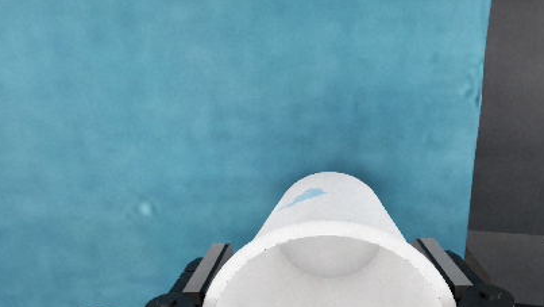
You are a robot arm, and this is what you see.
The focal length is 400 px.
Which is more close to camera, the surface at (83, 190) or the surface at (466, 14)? The surface at (466, 14)
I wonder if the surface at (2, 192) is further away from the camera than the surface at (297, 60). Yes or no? Yes
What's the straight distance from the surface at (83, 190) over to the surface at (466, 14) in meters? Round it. Approx. 0.19 meters
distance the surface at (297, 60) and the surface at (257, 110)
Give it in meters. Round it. Approx. 0.03 meters
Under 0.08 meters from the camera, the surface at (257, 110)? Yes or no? No
